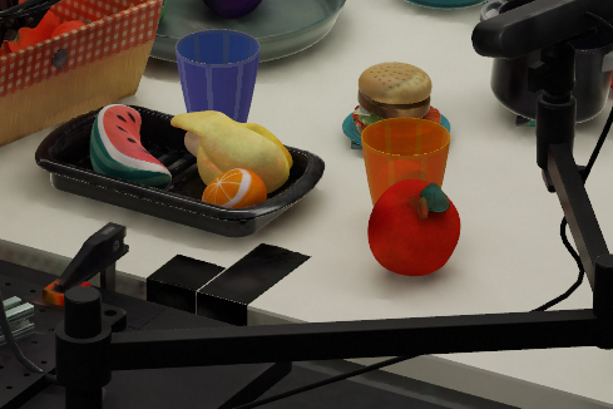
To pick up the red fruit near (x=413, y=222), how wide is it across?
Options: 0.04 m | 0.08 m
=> 0.08 m
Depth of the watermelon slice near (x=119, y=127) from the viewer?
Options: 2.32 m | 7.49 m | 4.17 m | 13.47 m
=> 4.17 m
